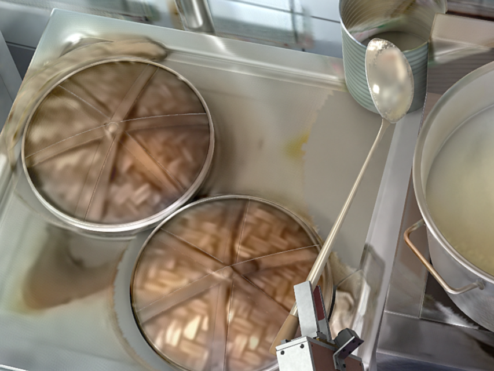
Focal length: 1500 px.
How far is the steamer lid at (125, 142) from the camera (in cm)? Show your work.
Real size ~ 29.1 cm
Endpoints: (26, 175), (210, 114)
Apparent size = sqrt((210 - 26)**2 + (175 - 114)**2) = 194 px
Depth = focal length * real size / apparent size = 1500 * 29.1 / 194 = 225.0 cm
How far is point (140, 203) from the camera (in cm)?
220.8
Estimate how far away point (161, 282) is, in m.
2.134
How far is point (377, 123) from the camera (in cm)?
229.3
